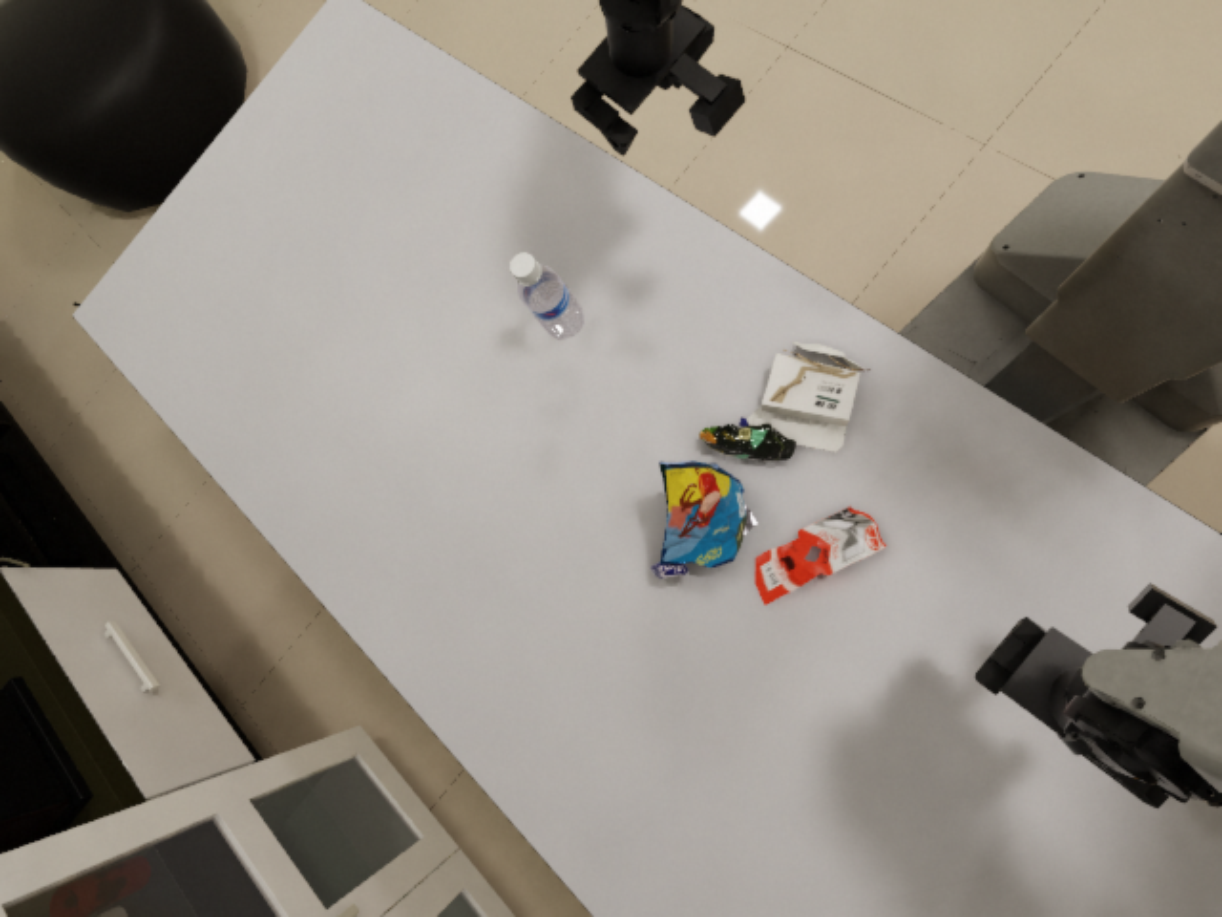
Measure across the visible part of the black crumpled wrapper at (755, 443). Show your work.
Real span ~ 10.8 cm
Edge pixels: (705, 443), (796, 443)
Span in pixels = 796 - 705 = 91 px
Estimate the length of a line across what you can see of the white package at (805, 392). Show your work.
Real span ~ 10.0 cm
Edge pixels: (767, 381), (851, 407)
Span in pixels = sqrt((851 - 767)**2 + (407 - 381)**2) = 88 px
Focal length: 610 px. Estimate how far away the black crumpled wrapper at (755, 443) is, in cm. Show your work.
Distance = focal length * real span / span in pixels = 610 * 10.8 / 91 = 72.4 cm
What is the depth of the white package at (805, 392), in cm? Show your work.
Distance = focal length * real span / span in pixels = 610 * 10.0 / 88 = 69.3 cm
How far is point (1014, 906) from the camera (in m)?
0.617
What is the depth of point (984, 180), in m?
1.509
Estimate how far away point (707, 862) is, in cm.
69.2
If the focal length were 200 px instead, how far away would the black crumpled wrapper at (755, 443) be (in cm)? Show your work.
Distance = focal length * real span / span in pixels = 200 * 10.8 / 91 = 23.7 cm
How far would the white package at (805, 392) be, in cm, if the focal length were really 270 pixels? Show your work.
Distance = focal length * real span / span in pixels = 270 * 10.0 / 88 = 30.7 cm
